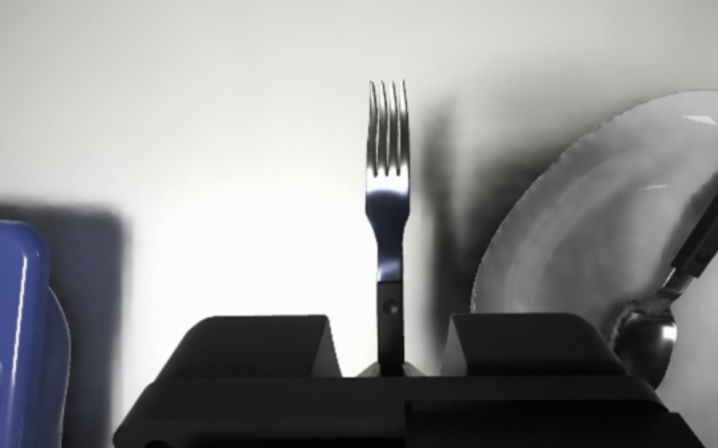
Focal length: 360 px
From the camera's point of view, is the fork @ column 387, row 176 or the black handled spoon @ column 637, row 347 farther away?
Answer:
The black handled spoon.
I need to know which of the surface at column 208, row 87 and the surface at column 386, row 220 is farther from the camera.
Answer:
The surface at column 208, row 87.
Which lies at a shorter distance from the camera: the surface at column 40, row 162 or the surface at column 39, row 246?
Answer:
The surface at column 39, row 246.
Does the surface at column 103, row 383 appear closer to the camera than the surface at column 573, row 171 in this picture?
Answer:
No.
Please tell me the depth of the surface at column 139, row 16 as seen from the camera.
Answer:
Approx. 23.0 cm.
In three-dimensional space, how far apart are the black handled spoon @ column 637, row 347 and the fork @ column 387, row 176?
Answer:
Approx. 18.0 cm.
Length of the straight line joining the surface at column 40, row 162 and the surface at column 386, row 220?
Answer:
Approx. 22.5 cm.
